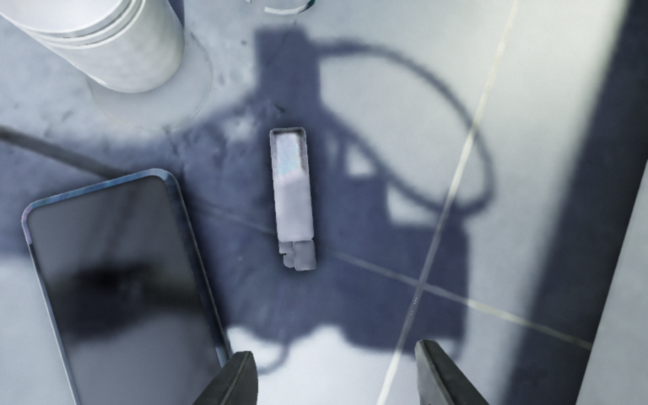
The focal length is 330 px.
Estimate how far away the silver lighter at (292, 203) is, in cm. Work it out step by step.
Physical span ~ 7.7 cm
Opposite edges: (286, 128), (298, 270)
Span in the image = sqrt((298 - 286)**2 + (270 - 128)**2) = 143 px
Depth = focal length * physical span / span in the image = 330 * 7.7 / 143 = 17.8 cm
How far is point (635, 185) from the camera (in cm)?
20.9
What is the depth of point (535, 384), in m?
0.196
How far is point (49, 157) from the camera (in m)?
0.175
